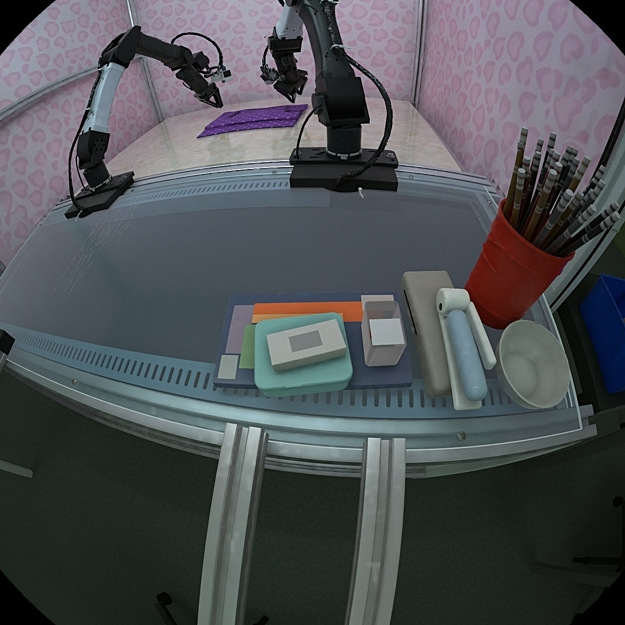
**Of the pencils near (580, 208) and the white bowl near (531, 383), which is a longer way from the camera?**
white bowl

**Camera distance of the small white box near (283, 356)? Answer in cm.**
20.7

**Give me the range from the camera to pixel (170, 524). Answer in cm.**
71.7

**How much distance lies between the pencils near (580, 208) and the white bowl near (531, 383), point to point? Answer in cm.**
17.8

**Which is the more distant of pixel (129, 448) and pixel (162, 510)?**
pixel (129, 448)

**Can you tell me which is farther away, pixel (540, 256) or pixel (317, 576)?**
pixel (317, 576)

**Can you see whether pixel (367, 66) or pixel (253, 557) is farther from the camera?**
pixel (367, 66)

